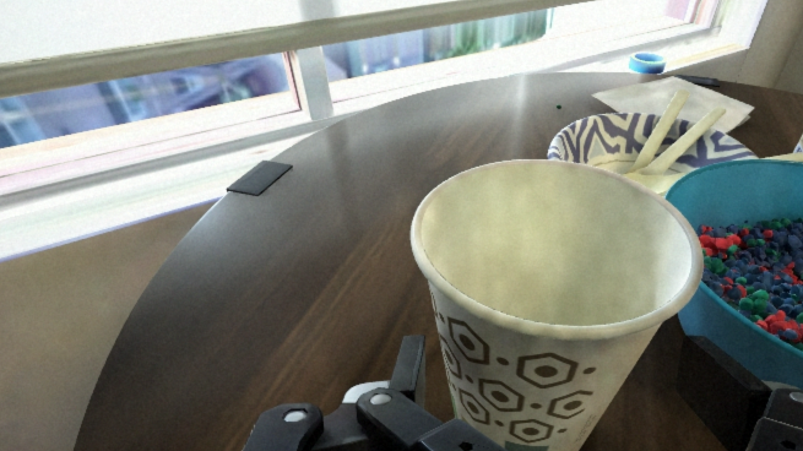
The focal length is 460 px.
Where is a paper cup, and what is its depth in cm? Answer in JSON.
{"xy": [551, 289], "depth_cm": 20.9}
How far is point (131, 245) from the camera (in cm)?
70.8
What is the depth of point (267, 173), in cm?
38.5
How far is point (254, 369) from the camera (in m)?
0.239
